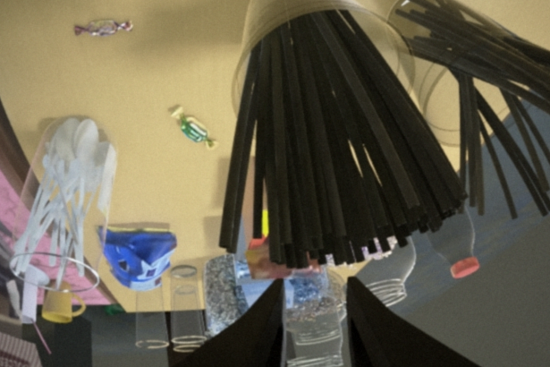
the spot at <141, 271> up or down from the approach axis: down
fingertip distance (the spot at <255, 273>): 12 inches
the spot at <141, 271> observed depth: 18 inches
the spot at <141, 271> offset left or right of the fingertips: 10 inches to the left
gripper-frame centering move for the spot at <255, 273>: 3 inches to the left, 7 inches down
